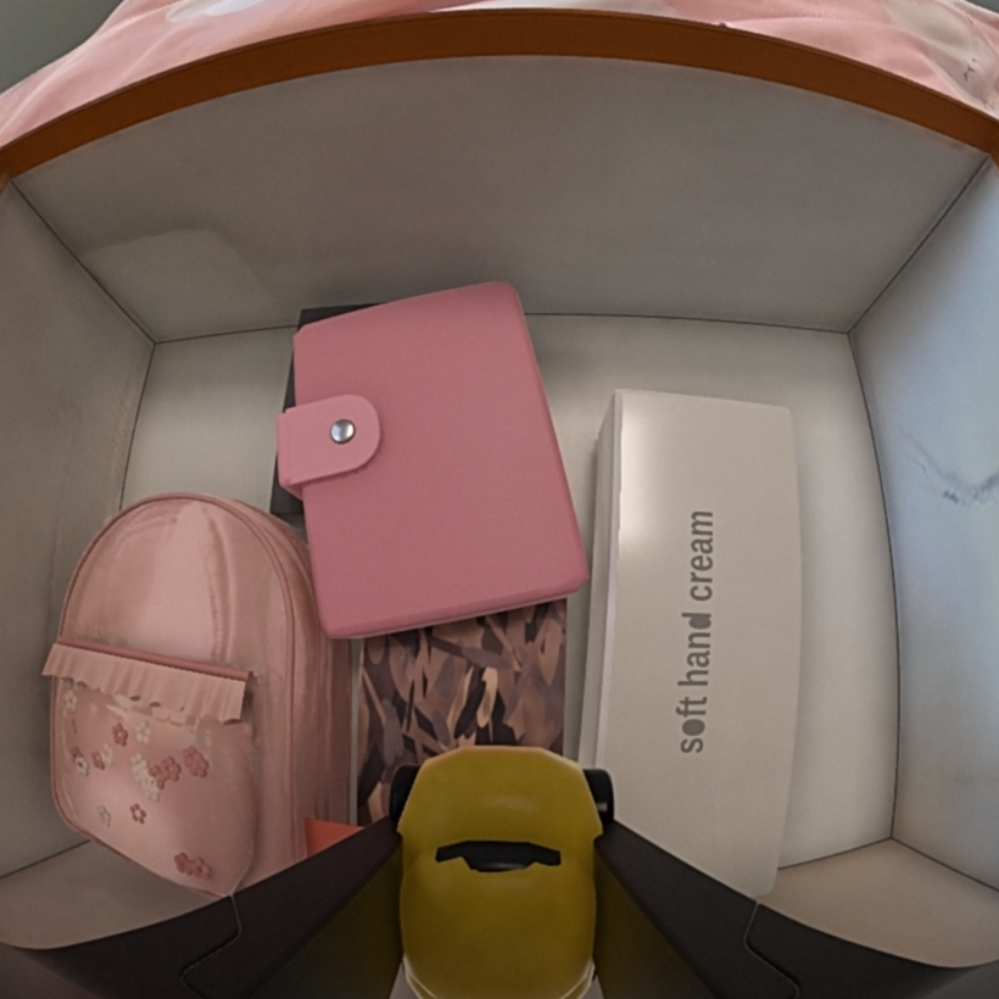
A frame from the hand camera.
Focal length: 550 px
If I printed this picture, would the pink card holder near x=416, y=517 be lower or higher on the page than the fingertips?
higher
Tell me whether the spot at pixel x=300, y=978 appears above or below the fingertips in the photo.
below
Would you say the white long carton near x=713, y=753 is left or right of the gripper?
right
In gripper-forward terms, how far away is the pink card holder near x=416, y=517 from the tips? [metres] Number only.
0.059
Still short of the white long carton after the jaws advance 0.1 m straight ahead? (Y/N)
N
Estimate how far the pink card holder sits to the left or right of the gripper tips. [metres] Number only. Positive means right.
-0.019
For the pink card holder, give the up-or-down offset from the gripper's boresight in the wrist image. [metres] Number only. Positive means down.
-0.052
